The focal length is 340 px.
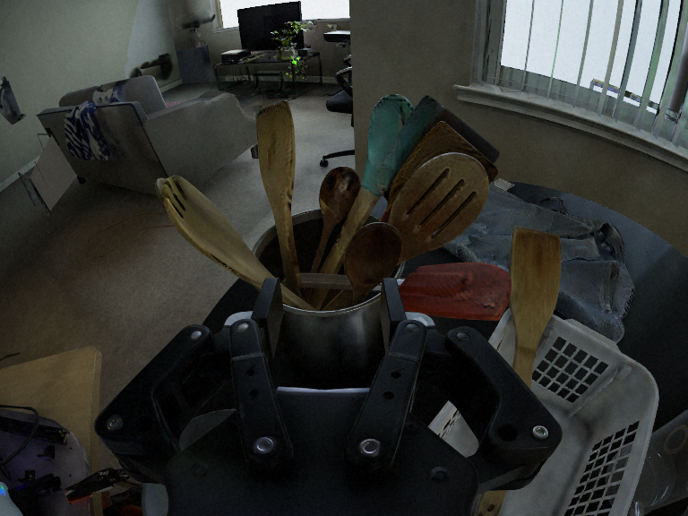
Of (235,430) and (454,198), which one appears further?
(454,198)

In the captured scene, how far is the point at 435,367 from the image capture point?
12.1 cm

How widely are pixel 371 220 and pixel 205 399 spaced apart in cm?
26.2

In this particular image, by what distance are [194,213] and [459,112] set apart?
0.944m

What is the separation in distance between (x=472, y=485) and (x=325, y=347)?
240 millimetres

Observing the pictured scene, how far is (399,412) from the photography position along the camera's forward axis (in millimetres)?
83

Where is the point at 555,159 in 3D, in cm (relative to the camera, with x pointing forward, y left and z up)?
(87.8, -64.3, 29.8)

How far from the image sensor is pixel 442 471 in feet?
0.238

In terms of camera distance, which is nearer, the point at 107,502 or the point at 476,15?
the point at 107,502

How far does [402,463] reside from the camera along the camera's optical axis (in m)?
0.076

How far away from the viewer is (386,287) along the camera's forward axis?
156 millimetres

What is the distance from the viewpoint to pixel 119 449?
0.075 metres

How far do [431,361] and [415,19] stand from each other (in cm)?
101.2

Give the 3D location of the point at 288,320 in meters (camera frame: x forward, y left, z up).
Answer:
(0.287, 0.047, -0.053)

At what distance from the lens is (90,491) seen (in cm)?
26.8

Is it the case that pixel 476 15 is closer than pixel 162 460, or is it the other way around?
pixel 162 460

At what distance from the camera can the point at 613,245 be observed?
0.525 m
